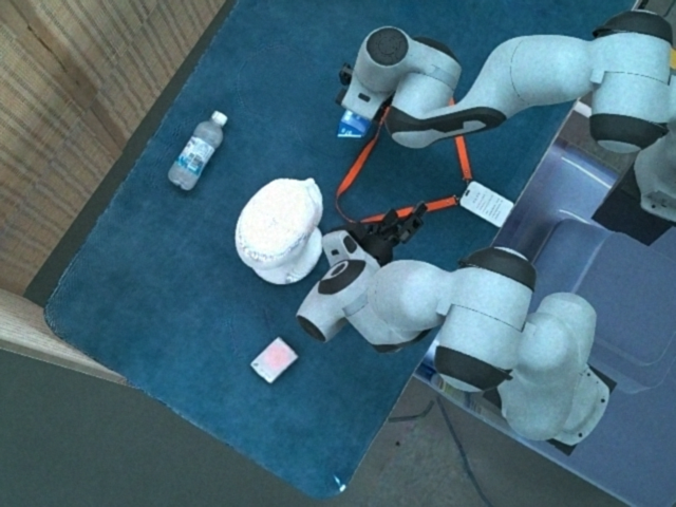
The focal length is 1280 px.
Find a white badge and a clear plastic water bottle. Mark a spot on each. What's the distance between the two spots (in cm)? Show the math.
White badge: at (498, 205), depth ≈ 257.7 cm
Clear plastic water bottle: at (205, 137), depth ≈ 257.5 cm
Difference across the image ≈ 60.4 cm
Depth difference = 257.7 - 257.5 = 0.2 cm
Distance = sqrt(difference across the image^2 + depth difference^2) = sqrt(60.4^2 + 0.2^2) = 60.4 cm
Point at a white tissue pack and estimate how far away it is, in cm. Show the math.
Location: (279, 352)
Edges: (260, 374), (288, 346)
Span in pixels = sqrt((288 - 260)^2 + (374 - 346)^2) = 40 px
Actual span ≈ 7.9 cm
Depth = focal length * actual span / span in pixels = 1280 * 7.9 / 40 = 252.8 cm
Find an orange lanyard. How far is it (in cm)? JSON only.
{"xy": [359, 162], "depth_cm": 260.4}
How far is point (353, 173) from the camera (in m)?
2.604
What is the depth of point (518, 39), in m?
2.019
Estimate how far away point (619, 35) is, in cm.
193.8
